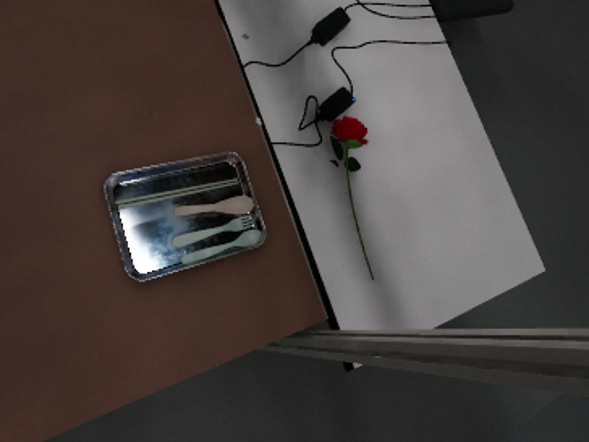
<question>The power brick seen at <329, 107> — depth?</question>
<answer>Approximately 94.3 cm.</answer>
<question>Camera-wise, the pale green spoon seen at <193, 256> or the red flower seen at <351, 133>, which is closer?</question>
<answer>The pale green spoon, it seems.</answer>
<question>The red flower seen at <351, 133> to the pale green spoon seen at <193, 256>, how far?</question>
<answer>Somewhere around 42.0 cm.</answer>
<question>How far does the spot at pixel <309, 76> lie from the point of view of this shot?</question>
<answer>I'd say 98.0 cm.</answer>
